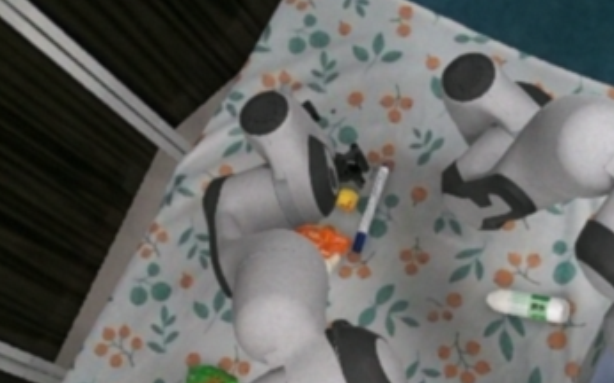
Question: Along the viewing direction, how far away is point 391,23?
(1) 7.2 feet
(2) 15.3 feet
(3) 68.9 feet
(4) 32.4 feet
Answer: 1

Question: Can you tell how far point 59,82 is from the camera?
(1) 8.0 feet
(2) 16.8 feet
Answer: 1

Question: What's the camera depth reading for point 34,327?
(1) 29.6 feet
(2) 8.6 feet
(3) 15.9 feet
(4) 4.6 feet
Answer: 2

Question: Straight-line distance, point 34,327 to point 483,167?
(1) 19.5 feet
(2) 1.9 feet
(3) 9.0 feet
(4) 4.2 feet
Answer: 4

